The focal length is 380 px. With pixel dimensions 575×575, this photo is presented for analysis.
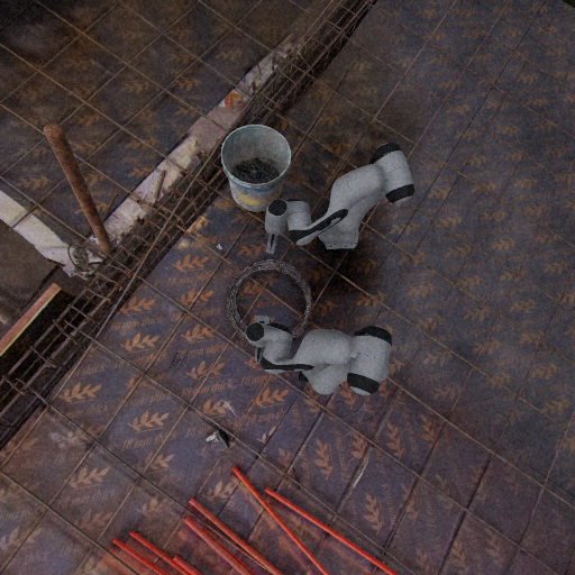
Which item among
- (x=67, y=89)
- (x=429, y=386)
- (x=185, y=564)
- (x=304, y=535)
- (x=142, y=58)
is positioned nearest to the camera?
(x=185, y=564)

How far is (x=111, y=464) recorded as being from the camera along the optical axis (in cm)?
164.5

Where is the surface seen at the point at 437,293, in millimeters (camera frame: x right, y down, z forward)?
(796, 33, 2002)

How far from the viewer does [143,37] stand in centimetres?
218.5

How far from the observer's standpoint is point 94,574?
1.54 meters

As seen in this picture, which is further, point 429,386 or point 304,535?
point 429,386

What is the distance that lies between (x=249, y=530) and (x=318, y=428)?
520mm

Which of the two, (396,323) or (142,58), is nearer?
(396,323)

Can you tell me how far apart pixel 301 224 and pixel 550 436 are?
1.67m

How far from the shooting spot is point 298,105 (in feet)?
7.09

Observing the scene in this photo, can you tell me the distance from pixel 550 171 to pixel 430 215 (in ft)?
2.83

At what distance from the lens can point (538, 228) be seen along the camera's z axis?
85.65 inches

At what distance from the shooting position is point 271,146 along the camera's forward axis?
6.045 feet

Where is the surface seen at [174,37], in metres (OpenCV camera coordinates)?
(-0.662, -1.465, 2.209)

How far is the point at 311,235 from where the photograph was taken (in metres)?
1.45

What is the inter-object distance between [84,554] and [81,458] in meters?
0.37

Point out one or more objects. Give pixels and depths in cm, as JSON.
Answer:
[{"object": "bucket", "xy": [246, 142], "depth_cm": 182.8}, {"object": "wire coil", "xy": [231, 298], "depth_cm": 184.4}, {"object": "red-orange conduit pipe", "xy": [211, 541], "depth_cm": 156.6}]

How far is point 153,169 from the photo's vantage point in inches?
78.55
